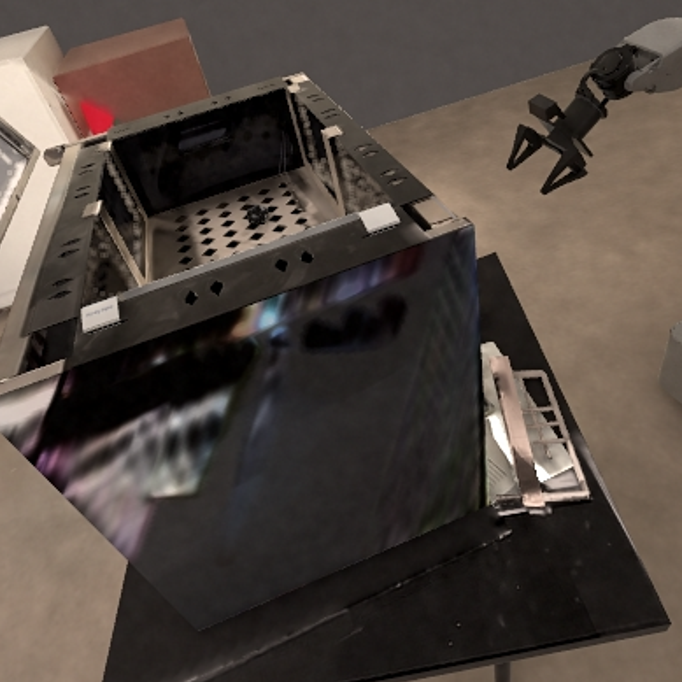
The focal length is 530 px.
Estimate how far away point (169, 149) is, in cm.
71.1
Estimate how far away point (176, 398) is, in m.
0.38
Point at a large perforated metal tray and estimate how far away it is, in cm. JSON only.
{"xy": [321, 211], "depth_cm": 66.0}
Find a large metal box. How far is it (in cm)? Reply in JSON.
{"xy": [304, 363], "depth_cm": 39.6}
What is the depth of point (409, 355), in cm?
42.7
